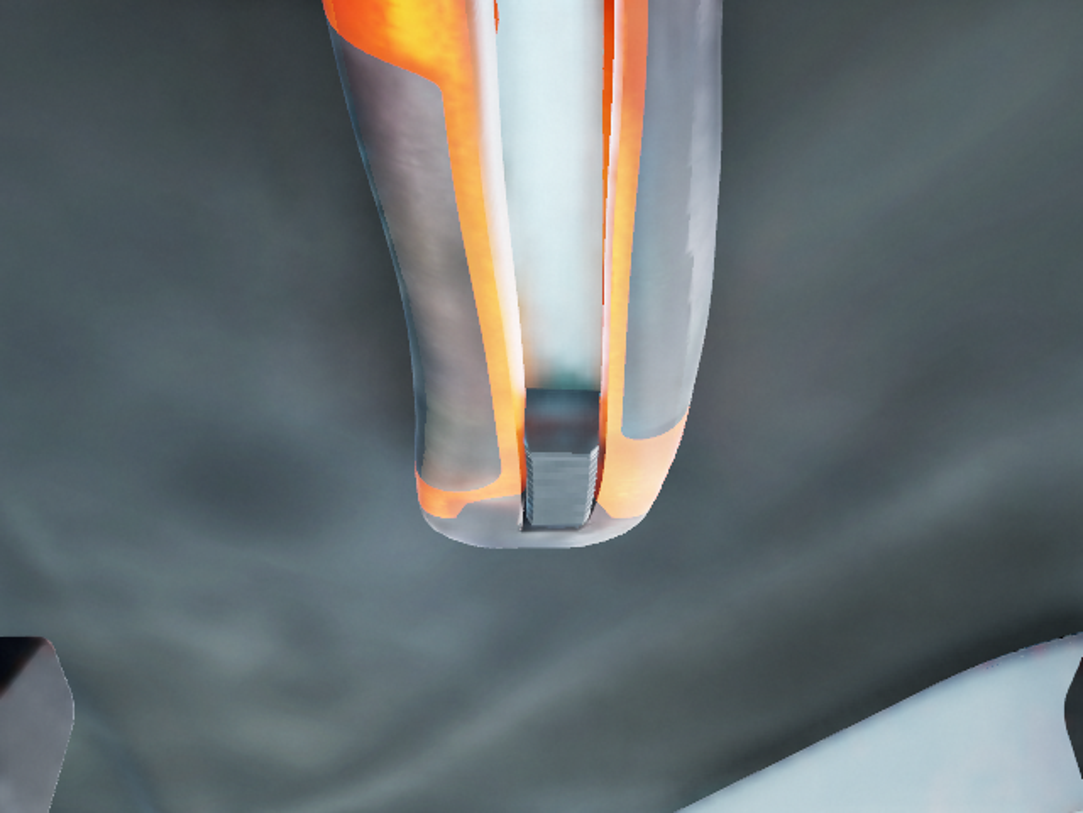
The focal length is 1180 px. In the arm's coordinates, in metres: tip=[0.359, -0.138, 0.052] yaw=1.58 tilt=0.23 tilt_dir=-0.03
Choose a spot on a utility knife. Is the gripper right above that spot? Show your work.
Utility knife: at (469, 166)
Spot straight below the gripper: (567, 276)
Gap right in the image ≈ -0.009 m
Gap up in the image ≈ 0.025 m
Image right, in the arm's axes = (cos(yaw), sin(yaw)) = (cos(1.58), sin(1.58)) = (-0.009, 1.000)
Image up, in the arm's axes = (-sin(yaw), cos(yaw)) = (-1.000, -0.009)
Move = gap right * image right + gap up * image up = -0.009 * (-0.009, 1.000) + 0.025 * (-1.000, -0.009) = (-0.025, -0.009) m
Goal = tip + move = (0.359, -0.138) + (-0.025, -0.009) = (0.334, -0.147) m
Length of the move = sqrt((-0.025)^2 + (-0.009)^2) = 0.027 m
Lined up (within 0.02 m)? 0.027 >= 0.02, so no
